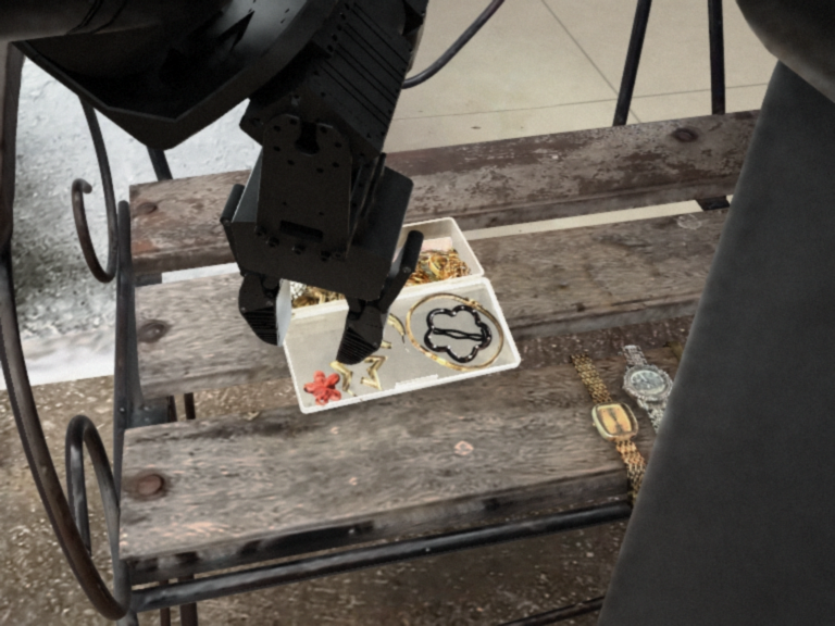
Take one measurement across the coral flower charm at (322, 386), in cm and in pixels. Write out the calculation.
Physical size ≈ 2.3 cm
Edges: (322, 371), (322, 405)
Apparent size = 405 − 371 = 34 px
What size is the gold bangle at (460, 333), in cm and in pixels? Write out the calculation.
Physical size ≈ 6.9 cm
Edges: (413, 305), (498, 356)
Apparent size = √((498 − 413)² + (356 − 305)²) = 99 px
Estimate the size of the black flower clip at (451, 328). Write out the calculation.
Physical size ≈ 4.7 cm
Edges: (426, 317), (489, 345)
Apparent size = √((489 − 426)² + (345 − 317)²) = 69 px
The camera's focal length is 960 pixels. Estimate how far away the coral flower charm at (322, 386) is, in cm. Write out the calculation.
Distance = focal length × physical size ÷ apparent size = 960 × 2.3 ÷ 34 = 64.9 cm
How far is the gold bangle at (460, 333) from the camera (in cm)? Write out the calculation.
Distance = focal length × physical size ÷ apparent size = 960 × 6.9 ÷ 99 = 66.9 cm
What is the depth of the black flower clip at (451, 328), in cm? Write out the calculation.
Distance = focal length × physical size ÷ apparent size = 960 × 4.7 ÷ 69 = 65.4 cm
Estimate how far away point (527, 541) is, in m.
1.106
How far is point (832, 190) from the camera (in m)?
0.228
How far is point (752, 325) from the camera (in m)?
0.270
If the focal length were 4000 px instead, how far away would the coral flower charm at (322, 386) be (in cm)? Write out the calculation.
Distance = focal length × physical size ÷ apparent size = 4000 × 2.3 ÷ 34 = 270.6 cm
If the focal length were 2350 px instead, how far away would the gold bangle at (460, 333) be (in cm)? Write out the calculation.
Distance = focal length × physical size ÷ apparent size = 2350 × 6.9 ÷ 99 = 163.8 cm
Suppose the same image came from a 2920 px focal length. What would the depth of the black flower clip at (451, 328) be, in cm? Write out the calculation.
Distance = focal length × physical size ÷ apparent size = 2920 × 4.7 ÷ 69 = 198.9 cm
